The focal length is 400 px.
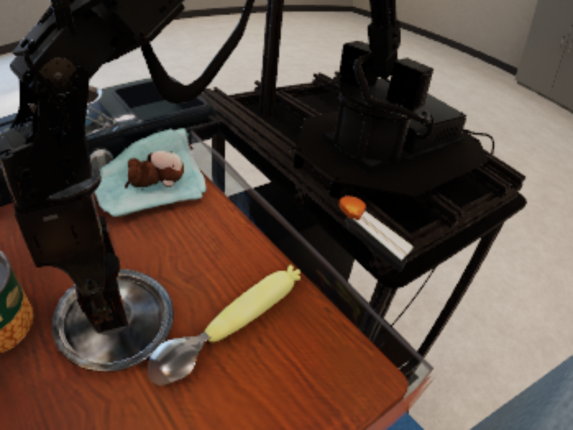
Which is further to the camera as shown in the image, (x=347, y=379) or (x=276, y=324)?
(x=276, y=324)

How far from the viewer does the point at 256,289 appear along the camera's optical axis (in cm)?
30.5

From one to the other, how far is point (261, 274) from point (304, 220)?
420 mm

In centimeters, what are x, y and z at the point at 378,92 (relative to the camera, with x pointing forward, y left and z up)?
(44.3, -10.7, 14.3)

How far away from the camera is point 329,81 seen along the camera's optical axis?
2.520 ft

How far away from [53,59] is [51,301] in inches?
8.63

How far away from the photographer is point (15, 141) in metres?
0.166

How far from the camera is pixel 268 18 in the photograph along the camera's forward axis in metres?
0.590

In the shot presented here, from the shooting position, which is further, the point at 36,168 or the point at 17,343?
the point at 17,343

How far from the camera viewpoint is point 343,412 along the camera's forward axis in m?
0.247

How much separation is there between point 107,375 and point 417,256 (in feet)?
1.137

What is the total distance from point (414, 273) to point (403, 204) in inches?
5.10

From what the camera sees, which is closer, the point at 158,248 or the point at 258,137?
the point at 158,248

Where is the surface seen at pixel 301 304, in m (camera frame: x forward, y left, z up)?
(0.321, -0.012, -0.073)

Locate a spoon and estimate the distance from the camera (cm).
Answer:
(271,289), 30.6 cm

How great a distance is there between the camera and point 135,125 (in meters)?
0.451

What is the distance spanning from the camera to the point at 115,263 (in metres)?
0.229

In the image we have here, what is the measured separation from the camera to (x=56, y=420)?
8.36 inches
